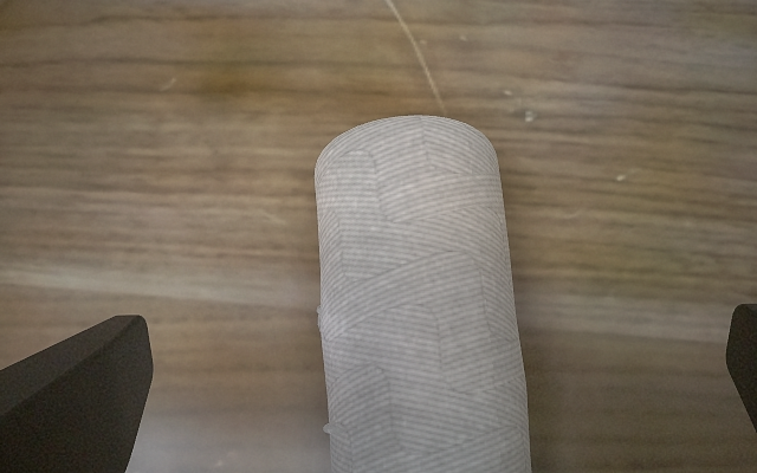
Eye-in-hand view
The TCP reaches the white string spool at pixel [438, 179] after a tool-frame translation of 0.5 cm right, 0.4 cm up and 7.1 cm forward.
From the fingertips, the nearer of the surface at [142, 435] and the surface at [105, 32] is the surface at [142, 435].
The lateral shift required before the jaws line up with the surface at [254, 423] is 4.4 cm left.
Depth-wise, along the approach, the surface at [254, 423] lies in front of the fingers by 7.7 cm.
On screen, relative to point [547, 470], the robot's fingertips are higher.
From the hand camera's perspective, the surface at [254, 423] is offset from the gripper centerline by 7.1 cm down.
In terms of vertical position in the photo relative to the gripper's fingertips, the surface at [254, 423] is further down.
